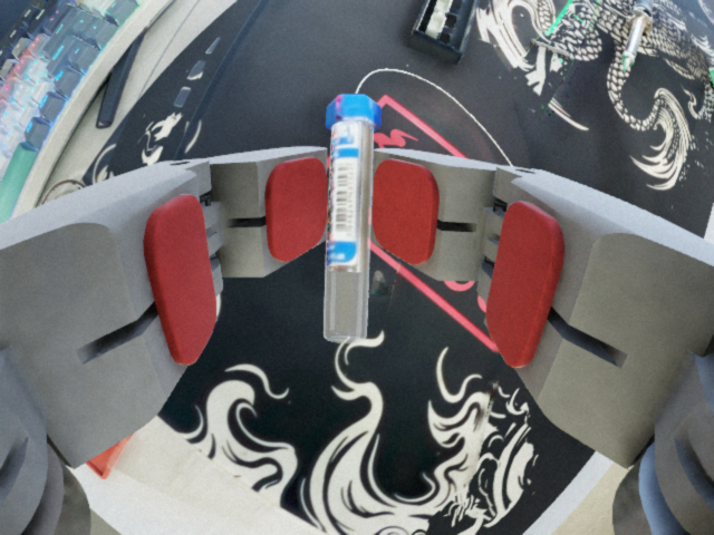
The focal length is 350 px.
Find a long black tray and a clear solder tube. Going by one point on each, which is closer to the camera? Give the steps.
Long black tray: pixel (428, 42), depth: about 16.6 cm
Clear solder tube: pixel (350, 195), depth: about 12.7 cm
Depths: 12.7 < 16.6
Closer to the camera: clear solder tube
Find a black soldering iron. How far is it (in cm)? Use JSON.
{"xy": [638, 13], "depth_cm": 16.9}
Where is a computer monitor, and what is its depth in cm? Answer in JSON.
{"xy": [118, 73], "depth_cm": 16.3}
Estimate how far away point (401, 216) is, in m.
0.106
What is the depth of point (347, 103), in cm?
12.6
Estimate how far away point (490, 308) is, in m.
0.073
